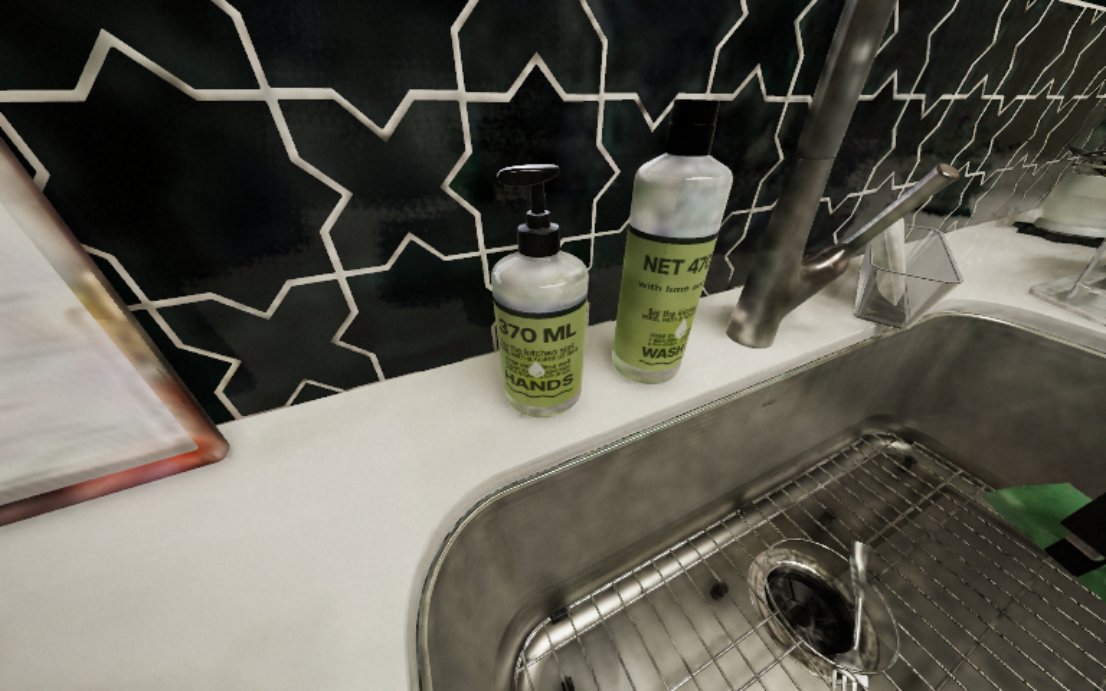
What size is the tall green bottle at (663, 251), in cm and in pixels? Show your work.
Physical span ~ 17.3 cm
Opposite edges: (628, 378), (690, 157)
Span in the image = sqrt((690 - 628)**2 + (378 - 157)**2) = 230 px
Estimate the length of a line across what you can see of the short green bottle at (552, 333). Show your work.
Physical span ~ 6.2 cm
Opposite edges: (497, 333), (584, 333)
Span in the image = 584 - 497 = 87 px
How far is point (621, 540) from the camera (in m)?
0.362
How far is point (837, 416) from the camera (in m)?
0.466
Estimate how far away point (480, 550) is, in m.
0.249
